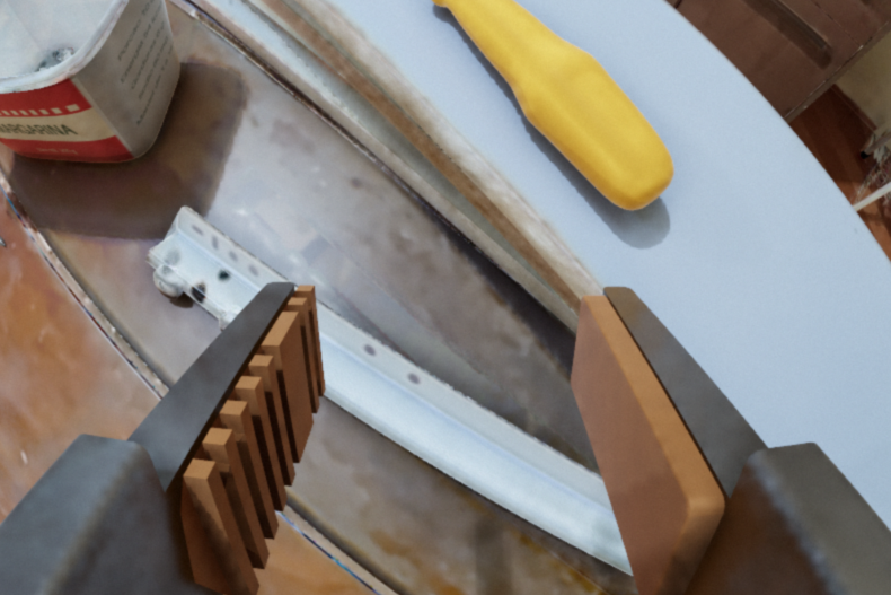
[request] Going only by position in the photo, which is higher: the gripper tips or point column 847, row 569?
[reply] The gripper tips
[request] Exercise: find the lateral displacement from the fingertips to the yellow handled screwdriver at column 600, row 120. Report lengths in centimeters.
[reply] right: 4
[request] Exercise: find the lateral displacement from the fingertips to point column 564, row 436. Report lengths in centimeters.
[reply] right: 4
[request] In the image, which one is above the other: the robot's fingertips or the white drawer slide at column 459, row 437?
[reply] The robot's fingertips
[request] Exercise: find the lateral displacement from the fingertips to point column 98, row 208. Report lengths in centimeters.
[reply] left: 16
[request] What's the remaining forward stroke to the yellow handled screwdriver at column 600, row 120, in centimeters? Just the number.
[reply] 6
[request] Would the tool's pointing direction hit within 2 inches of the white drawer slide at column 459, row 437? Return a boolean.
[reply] False
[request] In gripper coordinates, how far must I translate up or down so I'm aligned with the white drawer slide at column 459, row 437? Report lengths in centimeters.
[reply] down: 9
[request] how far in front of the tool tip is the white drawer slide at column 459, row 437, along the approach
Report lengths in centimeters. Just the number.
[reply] 9
